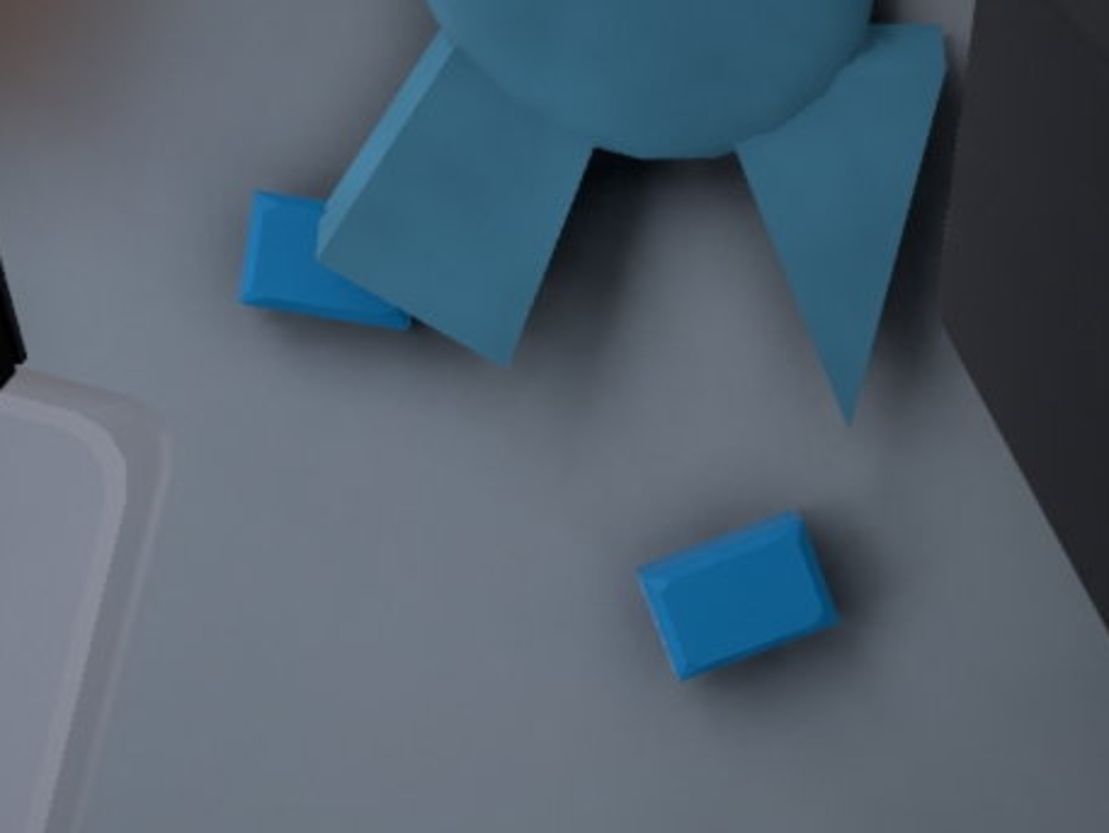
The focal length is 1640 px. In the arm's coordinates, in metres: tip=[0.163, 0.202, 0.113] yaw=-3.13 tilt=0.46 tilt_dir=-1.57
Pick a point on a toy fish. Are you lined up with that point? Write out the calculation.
Toy fish: at (510, 134)
Going straight down, the gripper lands at: (470, 209)
Offset right in the picture ≈ 0.003 m
Offset up in the picture ≈ 0.006 m
Picture right, in the arm's axes = (cos(yaw), sin(yaw)) = (cos(-3.13), sin(-3.13)) = (-1.000, -0.012)
Picture up, in the arm's axes = (-sin(yaw), cos(yaw)) = (0.012, -1.000)
Move = offset right × picture right + offset up × picture up = 0.003 × (-1.000, -0.012) + 0.006 × (0.012, -1.000) = (-0.003, -0.006) m
New position = tip + move = (0.163, 0.202) + (-0.003, -0.006) = (0.160, 0.196) m
Length of the move = √((-0.003)² + (-0.006)²) = 0.007 m
Lined up (within 0.02 m)? 0.007 < 0.02, so yes
